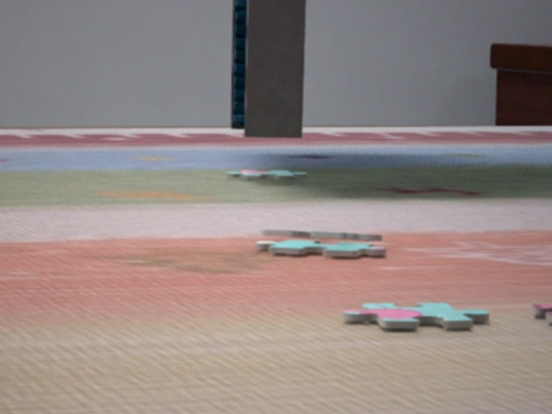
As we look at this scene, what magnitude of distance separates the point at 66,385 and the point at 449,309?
9.1cm

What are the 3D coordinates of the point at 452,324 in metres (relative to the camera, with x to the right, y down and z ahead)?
(0.029, 0.019, 0.360)

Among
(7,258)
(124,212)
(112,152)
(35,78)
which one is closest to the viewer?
(7,258)

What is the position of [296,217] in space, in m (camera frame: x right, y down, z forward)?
(0.005, 0.003, 0.547)

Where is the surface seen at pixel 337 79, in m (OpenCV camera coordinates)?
(0.050, -0.104, 1.786)

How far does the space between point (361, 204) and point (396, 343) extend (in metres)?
0.239

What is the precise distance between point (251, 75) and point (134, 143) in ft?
0.609

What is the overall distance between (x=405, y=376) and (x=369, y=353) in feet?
0.068

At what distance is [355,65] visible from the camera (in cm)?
179.0

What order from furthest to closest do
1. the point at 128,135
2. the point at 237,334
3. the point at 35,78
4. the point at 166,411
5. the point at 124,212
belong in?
the point at 35,78
the point at 128,135
the point at 124,212
the point at 237,334
the point at 166,411

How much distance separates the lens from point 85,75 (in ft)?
5.634

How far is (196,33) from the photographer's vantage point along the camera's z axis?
1743 mm

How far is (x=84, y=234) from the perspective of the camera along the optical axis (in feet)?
1.646

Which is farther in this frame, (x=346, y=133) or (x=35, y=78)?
(x=35, y=78)

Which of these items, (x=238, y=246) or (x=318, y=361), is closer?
(x=318, y=361)

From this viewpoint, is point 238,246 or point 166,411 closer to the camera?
point 166,411

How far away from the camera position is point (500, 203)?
59.4 centimetres

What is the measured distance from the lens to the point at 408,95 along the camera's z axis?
1.807 m

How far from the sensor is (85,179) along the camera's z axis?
65.2 centimetres

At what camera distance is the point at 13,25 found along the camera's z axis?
5.561 feet

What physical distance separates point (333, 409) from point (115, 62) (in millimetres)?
1447

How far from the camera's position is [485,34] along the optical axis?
1.824 metres

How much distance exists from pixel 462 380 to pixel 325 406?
0.098 ft
